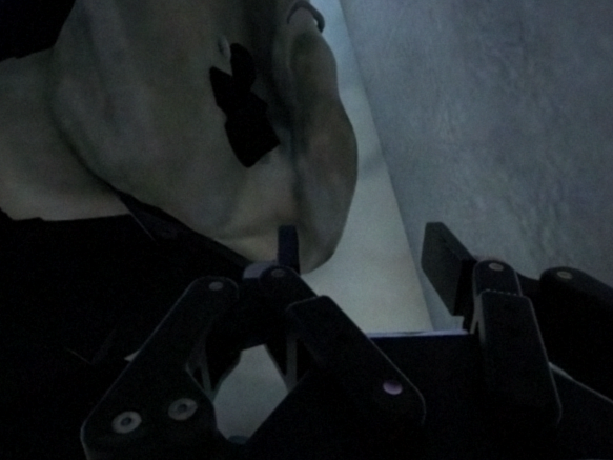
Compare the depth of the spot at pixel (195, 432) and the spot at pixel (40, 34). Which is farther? The spot at pixel (40, 34)
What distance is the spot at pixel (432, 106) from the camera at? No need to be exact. 23 centimeters
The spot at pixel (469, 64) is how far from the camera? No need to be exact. 20 centimeters
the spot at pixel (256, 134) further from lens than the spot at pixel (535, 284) Yes
